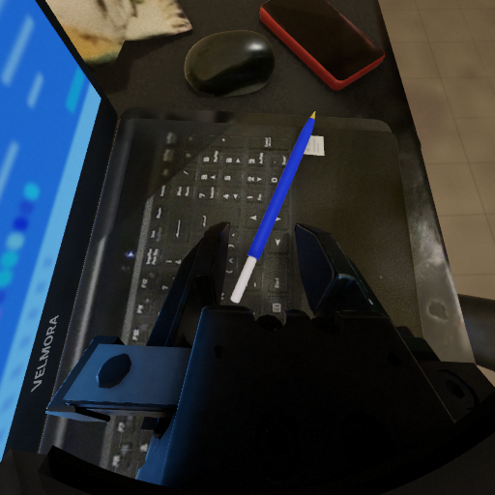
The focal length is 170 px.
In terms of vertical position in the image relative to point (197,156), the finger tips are further down.
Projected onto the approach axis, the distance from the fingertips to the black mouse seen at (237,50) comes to 16 centimeters.
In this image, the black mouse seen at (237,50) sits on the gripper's left.
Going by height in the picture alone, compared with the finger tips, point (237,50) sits higher.
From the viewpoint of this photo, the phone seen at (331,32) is 20 centimeters away.
